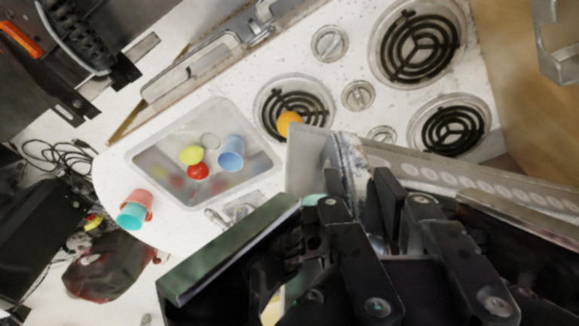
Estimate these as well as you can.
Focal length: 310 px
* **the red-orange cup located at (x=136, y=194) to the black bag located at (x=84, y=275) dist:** 105.9cm
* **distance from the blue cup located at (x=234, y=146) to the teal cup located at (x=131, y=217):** 25.6cm
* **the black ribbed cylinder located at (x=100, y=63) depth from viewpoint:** 27.7cm
